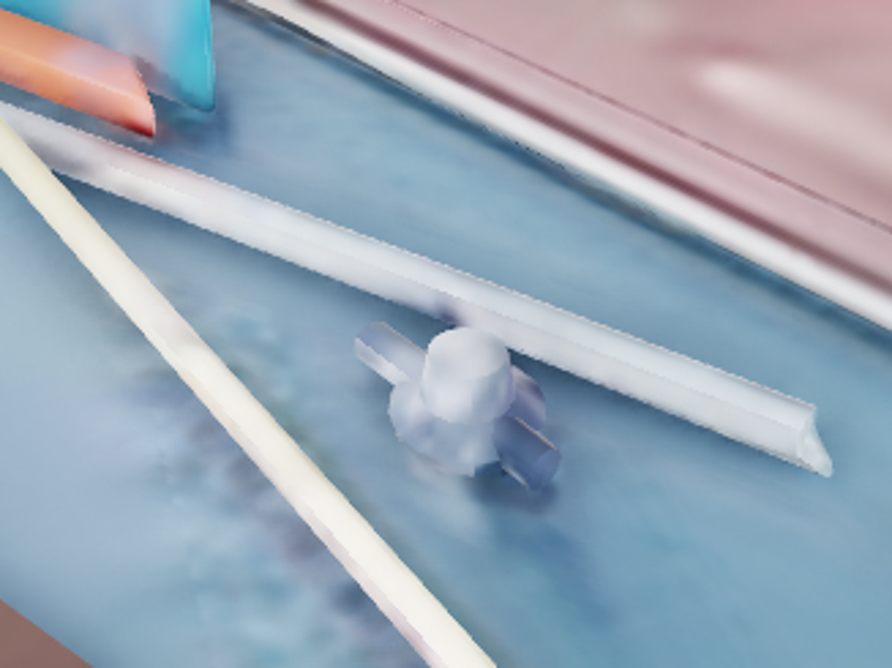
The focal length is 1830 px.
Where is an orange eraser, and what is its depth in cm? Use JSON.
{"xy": [83, 61], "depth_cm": 30.3}
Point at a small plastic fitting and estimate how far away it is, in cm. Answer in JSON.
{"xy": [481, 421], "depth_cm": 22.9}
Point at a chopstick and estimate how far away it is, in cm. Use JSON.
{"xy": [241, 415], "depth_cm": 22.7}
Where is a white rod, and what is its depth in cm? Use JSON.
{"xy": [323, 241], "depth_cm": 26.4}
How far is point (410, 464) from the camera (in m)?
0.23
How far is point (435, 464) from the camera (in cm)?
23.0
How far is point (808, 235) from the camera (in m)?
0.26
